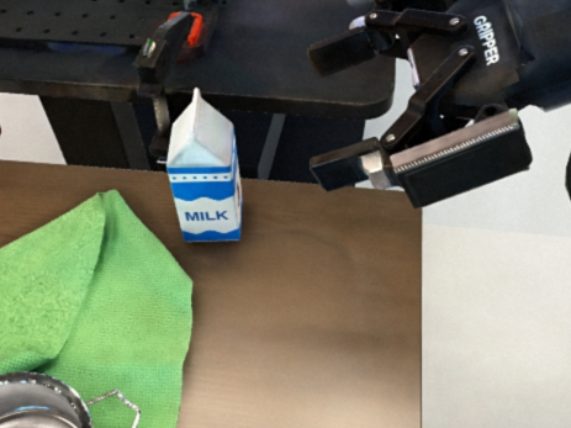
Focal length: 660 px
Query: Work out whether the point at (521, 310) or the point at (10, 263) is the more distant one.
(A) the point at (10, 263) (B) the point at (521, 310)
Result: B
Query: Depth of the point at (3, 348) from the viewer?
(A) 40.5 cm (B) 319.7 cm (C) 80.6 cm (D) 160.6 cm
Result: A
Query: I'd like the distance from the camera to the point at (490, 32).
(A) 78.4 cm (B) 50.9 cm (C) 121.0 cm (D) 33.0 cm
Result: D
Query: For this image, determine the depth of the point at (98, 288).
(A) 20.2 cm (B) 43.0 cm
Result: B
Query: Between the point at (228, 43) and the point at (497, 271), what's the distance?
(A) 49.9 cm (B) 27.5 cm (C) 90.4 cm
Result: C
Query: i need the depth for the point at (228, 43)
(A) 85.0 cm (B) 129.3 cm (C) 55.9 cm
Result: C
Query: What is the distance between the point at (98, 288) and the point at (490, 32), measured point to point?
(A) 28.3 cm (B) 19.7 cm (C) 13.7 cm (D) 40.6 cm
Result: A
